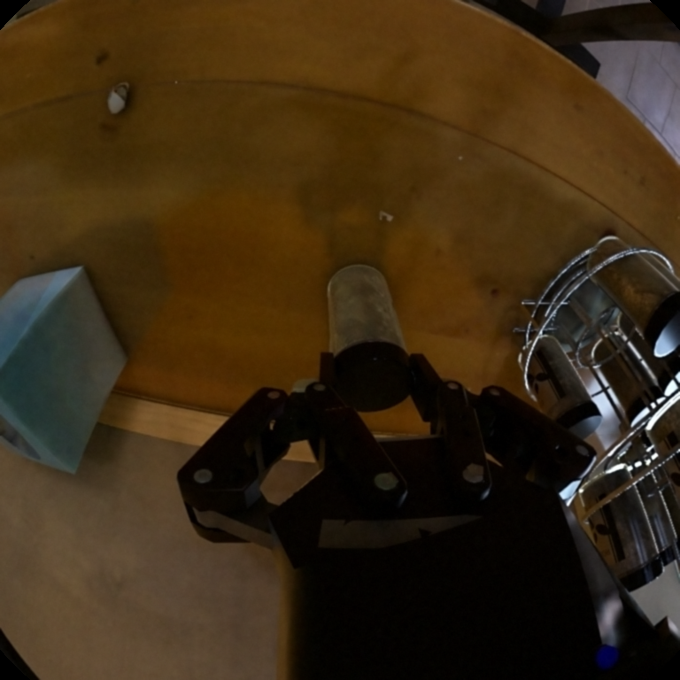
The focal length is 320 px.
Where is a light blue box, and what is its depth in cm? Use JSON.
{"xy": [44, 321], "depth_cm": 15.9}
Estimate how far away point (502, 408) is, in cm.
11.6
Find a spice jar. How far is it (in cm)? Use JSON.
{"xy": [370, 310], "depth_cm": 17.3}
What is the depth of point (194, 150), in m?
0.156
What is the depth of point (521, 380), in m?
0.303
